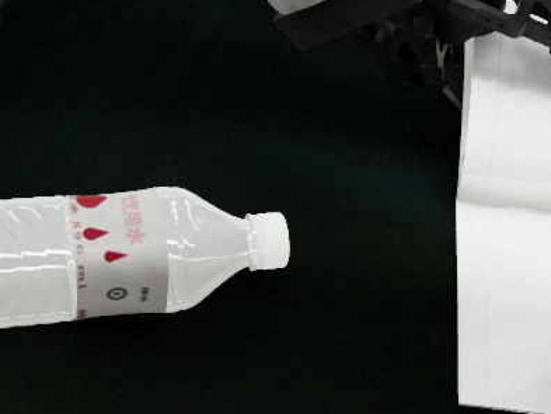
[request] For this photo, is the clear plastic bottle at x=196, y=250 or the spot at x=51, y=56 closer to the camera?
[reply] the clear plastic bottle at x=196, y=250
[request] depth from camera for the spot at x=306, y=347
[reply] 985 millimeters
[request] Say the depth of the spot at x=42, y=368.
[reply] 960 millimeters
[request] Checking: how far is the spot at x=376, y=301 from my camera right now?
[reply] 1012 millimeters
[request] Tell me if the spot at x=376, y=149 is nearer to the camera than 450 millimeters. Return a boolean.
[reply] false
